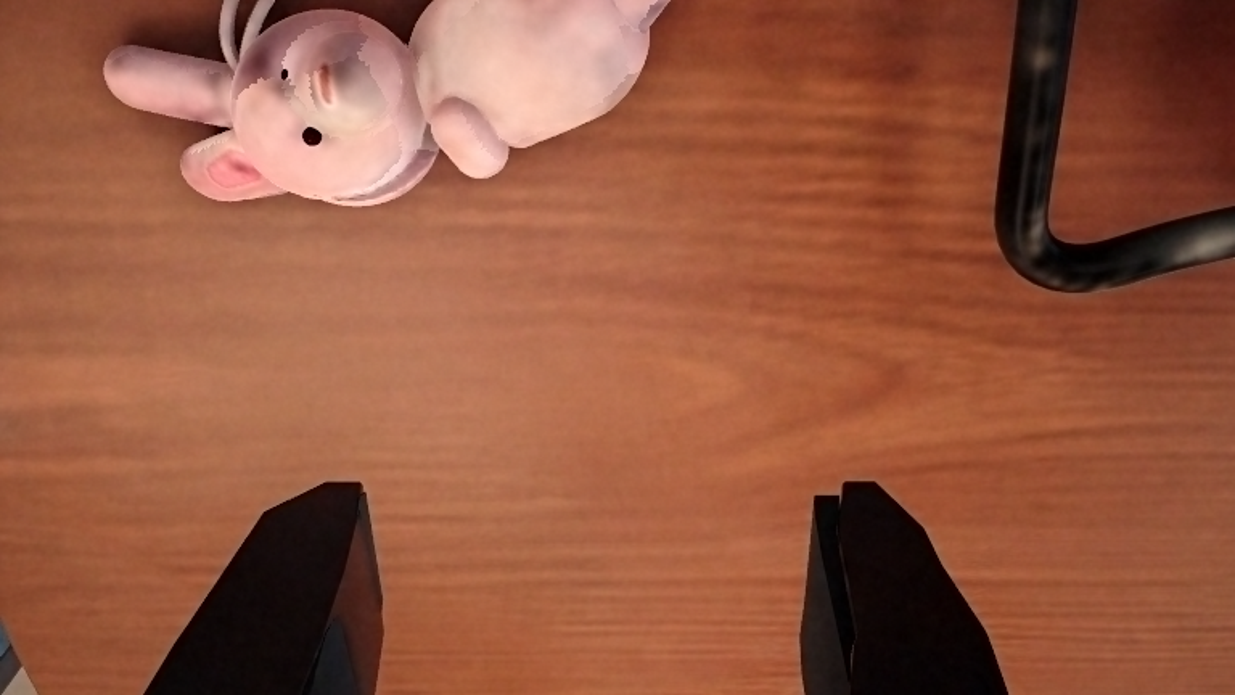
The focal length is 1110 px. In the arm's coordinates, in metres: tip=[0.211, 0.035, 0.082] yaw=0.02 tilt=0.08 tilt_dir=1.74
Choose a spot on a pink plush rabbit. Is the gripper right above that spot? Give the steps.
Pink plush rabbit: at (344, 100)
Going straight down, the gripper lands at: (606, 196)
Offset right in the picture ≈ -0.039 m
Offset up in the picture ≈ 0.035 m
Picture right, in the arm's axes = (cos(yaw), sin(yaw)) = (cos(0.02), sin(0.02)) = (1.000, 0.020)
Picture up, in the arm's axes = (-sin(yaw), cos(yaw)) = (-0.020, 1.000)
Move = offset right × picture right + offset up × picture up = -0.039 × (1.000, 0.020) + 0.035 × (-0.020, 1.000) = (-0.040, 0.034) m
New position = tip + move = (0.211, 0.035) + (-0.040, 0.034) = (0.171, 0.069) m
Distance to move = √((-0.040)² + 0.034²) = 0.052 m
Lined up (within 0.02 m)? 0.052 ≥ 0.02, so no
